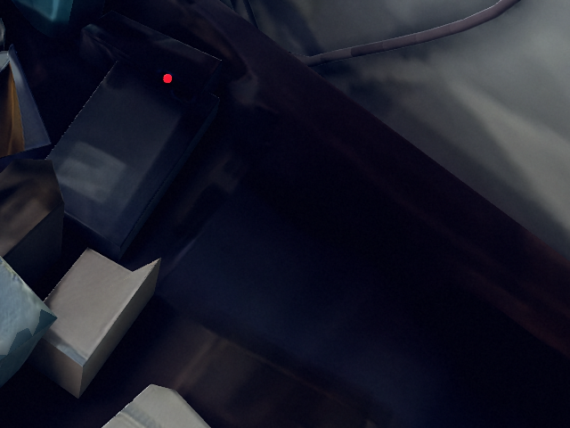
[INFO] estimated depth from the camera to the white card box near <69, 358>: 0.998 m
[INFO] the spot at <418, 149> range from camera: 1.177 m
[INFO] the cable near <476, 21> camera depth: 1.079 m
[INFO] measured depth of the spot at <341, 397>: 1.066 m
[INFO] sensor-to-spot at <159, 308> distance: 1.077 m
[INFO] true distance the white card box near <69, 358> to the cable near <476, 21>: 0.343 m
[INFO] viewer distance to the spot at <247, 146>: 1.154 m
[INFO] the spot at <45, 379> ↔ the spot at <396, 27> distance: 0.349 m
